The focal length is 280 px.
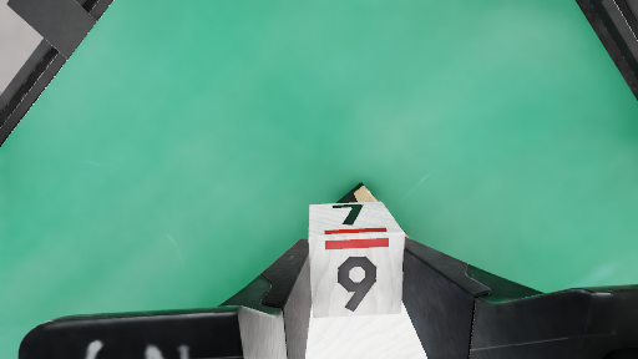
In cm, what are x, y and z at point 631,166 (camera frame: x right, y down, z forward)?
(25.3, -1.1, 23.0)

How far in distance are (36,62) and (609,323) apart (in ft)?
1.024

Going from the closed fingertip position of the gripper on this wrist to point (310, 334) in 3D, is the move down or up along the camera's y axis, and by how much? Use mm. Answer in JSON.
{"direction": "down", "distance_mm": 57}

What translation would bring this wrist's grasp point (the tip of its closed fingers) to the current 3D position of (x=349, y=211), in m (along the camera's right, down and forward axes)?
(0.000, -0.016, -0.003)

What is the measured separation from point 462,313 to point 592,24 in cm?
25.5

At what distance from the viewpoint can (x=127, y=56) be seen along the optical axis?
7.88 inches

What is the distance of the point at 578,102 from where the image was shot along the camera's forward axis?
0.709 feet

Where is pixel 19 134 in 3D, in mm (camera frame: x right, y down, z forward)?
(-223, -34, 212)

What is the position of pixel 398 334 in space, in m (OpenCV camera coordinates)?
(0.044, 0.086, 0.157)

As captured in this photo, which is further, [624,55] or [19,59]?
[19,59]

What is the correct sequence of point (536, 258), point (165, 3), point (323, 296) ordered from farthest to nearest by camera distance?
point (536, 258), point (165, 3), point (323, 296)

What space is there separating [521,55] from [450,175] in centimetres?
9.8

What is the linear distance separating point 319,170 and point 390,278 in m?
0.140

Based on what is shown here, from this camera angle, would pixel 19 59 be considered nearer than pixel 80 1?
No

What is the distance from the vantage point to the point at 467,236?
243 mm

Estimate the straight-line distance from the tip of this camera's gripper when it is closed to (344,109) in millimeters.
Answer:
130

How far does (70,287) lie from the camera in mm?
246

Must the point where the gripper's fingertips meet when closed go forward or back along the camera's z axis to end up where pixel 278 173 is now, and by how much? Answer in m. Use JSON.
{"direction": "forward", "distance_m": 0.114}

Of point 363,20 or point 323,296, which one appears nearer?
point 323,296

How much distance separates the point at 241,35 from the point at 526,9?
0.657 feet

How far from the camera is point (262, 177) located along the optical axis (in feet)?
0.738

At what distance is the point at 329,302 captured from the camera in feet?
0.308

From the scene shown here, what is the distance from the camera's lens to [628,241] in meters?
0.248

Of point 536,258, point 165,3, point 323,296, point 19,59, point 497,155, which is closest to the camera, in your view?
point 323,296

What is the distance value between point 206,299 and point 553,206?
30.9cm

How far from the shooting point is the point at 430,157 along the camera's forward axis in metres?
0.224

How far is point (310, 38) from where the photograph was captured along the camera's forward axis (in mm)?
200
